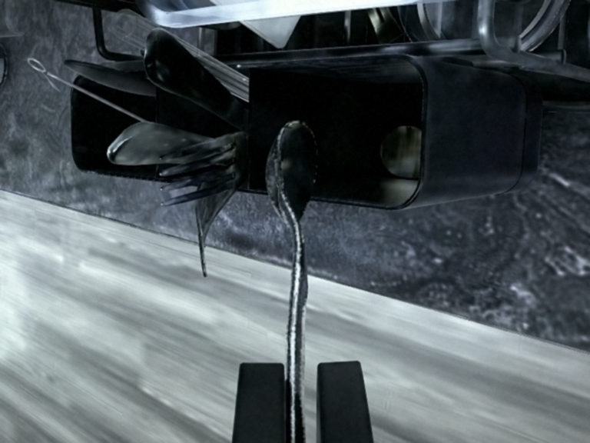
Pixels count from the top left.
Q: Tell me which of the fork near x=236, y=171 and the metal spoon near x=293, y=144 is more distant from the lens.
A: fork
Q: Estimate the distance between the camera and pixel x=531, y=423. Report lengths in centimeters. Just the number.
A: 129.8
Q: Checking: how far is the dark utensil near x=120, y=76 from my camera right now, in centimeters? Just the number.
A: 34.8
Q: Give me the depth of the black utensil near x=160, y=68. Report lengths in centimeters. Just the number.
A: 22.1
Q: how far away is pixel x=200, y=278 from the camera in this shot
Report lengths in centimeters. Just the number.
A: 195.4
Q: camera to pixel x=507, y=169 longer than camera to pixel x=199, y=331? (Y/N)
A: N
Q: Let me know the depth of pixel x=306, y=209. Report lengths in centimeters. Just the number.
A: 50.6
Q: From where this photo was taken, how far away is pixel x=430, y=299, in centimeters? Just the number.
A: 43.7
